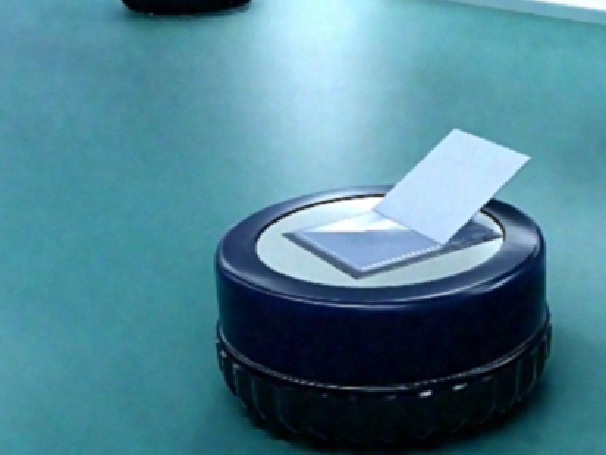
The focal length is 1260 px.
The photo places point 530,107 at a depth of thirty-six centimetres.
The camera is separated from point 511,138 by thirty-three centimetres.
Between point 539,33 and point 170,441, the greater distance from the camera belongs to point 539,33.
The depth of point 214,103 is thirty-eight centimetres.
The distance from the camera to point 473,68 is forty centimetres.
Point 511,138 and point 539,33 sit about thirteen centimetres from each other.
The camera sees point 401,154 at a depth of thirty-two centimetres.
